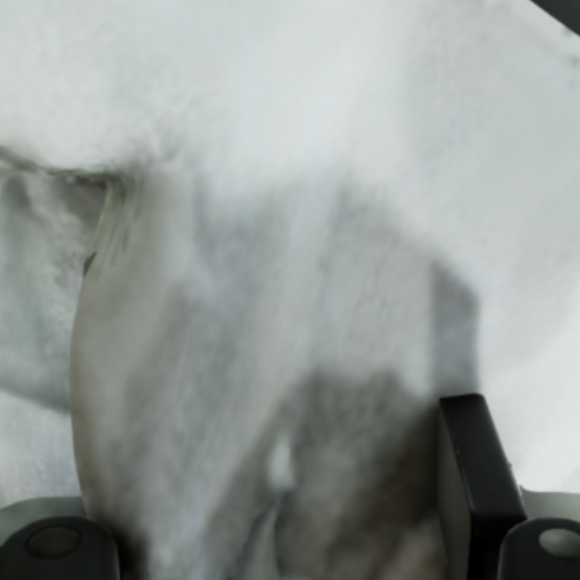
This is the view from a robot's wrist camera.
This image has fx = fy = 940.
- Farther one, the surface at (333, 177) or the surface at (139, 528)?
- The surface at (333, 177)
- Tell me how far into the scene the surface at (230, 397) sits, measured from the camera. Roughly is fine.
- 4 inches
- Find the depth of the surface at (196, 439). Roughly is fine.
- 4 inches
